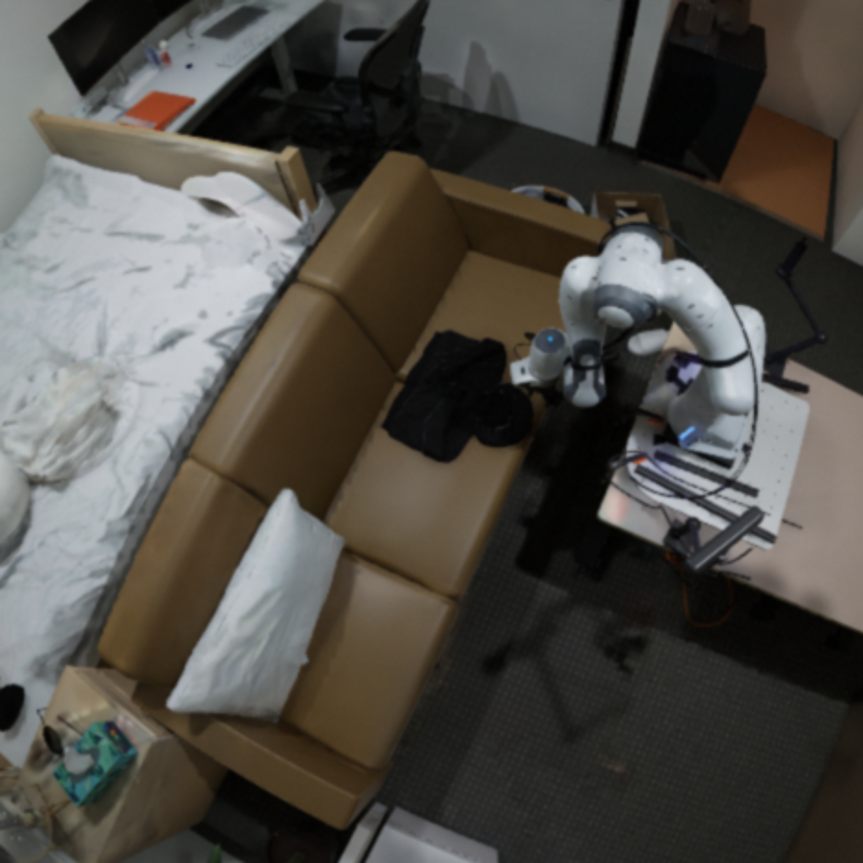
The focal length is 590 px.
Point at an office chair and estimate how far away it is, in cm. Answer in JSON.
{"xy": [372, 100], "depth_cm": 212.1}
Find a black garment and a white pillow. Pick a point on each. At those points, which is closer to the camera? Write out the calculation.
Black garment: pixel (449, 366), depth ≈ 191.6 cm
White pillow: pixel (300, 562), depth ≈ 144.5 cm
Comparison: 144.5 < 191.6
Closer to the camera: white pillow
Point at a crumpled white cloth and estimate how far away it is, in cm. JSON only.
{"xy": [74, 418], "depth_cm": 160.8}
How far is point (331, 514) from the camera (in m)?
1.812
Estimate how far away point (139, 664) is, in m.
1.245
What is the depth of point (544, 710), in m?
1.962
